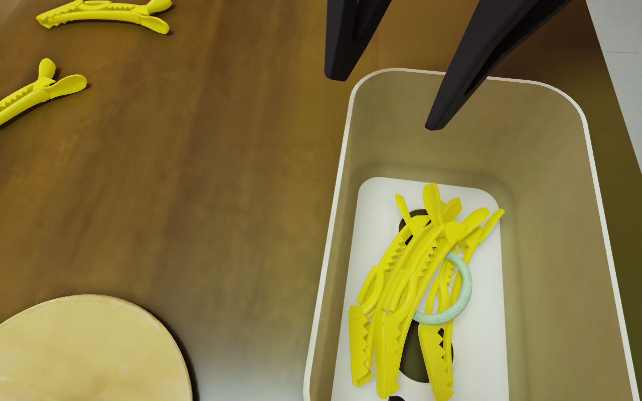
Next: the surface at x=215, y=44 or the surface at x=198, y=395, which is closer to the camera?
the surface at x=198, y=395
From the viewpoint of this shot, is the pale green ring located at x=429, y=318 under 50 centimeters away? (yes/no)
yes
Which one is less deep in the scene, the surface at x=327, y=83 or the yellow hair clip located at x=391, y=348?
the yellow hair clip located at x=391, y=348
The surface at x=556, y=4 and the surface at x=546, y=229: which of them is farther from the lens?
the surface at x=546, y=229
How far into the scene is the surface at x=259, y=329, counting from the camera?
23.2 centimeters
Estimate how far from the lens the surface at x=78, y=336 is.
22.2 centimeters
